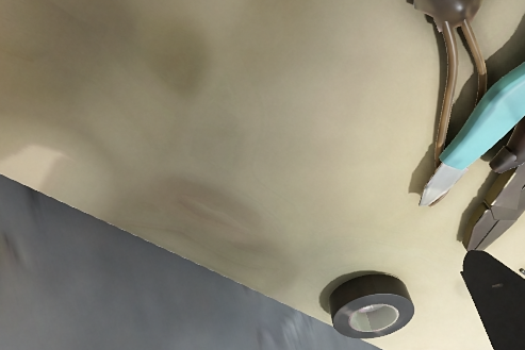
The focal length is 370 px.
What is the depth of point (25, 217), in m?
0.258
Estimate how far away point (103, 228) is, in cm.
29.6
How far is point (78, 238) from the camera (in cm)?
27.6
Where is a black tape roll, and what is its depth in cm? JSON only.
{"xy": [351, 311], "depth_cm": 29.3}
